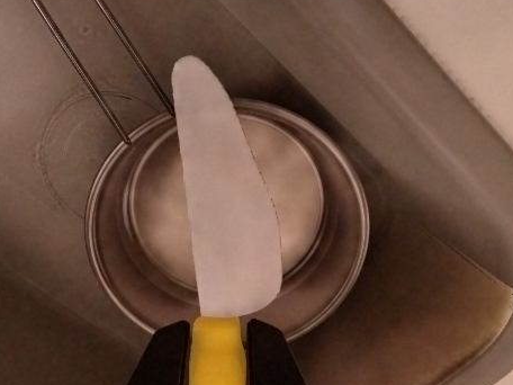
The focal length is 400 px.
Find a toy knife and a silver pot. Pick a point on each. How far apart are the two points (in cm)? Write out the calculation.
Toy knife: pixel (227, 184), depth ~ 11.2 cm
Silver pot: pixel (136, 184), depth ~ 16.1 cm
Gap across the image ~ 3.7 cm
Depth gap = 16.1 - 11.2 = 4.9 cm
Straight-line distance = sqrt(gap across the image**2 + depth gap**2) = sqrt(3.7**2 + 4.9**2) = 6.1 cm
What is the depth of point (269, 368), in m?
0.105
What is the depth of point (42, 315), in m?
0.172
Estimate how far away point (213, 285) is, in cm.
11.9
